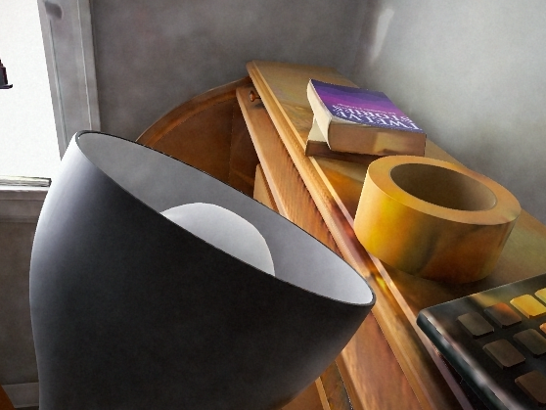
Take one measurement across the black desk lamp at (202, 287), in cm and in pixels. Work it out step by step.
Real span ≈ 12.3 cm
Edges: (29, 286), (371, 288)
Span in pixels = √((371 − 29)² + (288 − 286)²) = 342 px
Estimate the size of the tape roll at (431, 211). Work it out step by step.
Real span ≈ 10.1 cm
Edges: (361, 195), (505, 243)
Span in pixels = √((505 − 361)² + (243 − 195)²) = 152 px
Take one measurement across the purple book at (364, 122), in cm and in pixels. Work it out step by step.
Real span ≈ 12.6 cm
Edges: (314, 113), (426, 134)
Span in pixels = √((426 − 314)² + (134 − 113)²) = 114 px
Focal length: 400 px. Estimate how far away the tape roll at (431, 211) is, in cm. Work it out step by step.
Distance = focal length × real span / span in pixels = 400 × 10.1 / 152 = 26.6 cm
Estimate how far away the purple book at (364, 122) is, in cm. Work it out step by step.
Distance = focal length × real span / span in pixels = 400 × 12.6 / 114 = 44.2 cm
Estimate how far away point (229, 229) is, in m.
0.147
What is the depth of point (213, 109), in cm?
87.7
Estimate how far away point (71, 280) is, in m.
0.108
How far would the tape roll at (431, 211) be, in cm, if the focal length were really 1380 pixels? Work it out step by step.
Distance = focal length × real span / span in pixels = 1380 × 10.1 / 152 = 91.7 cm
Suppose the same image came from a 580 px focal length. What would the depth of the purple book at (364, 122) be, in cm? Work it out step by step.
Distance = focal length × real span / span in pixels = 580 × 12.6 / 114 = 64.1 cm
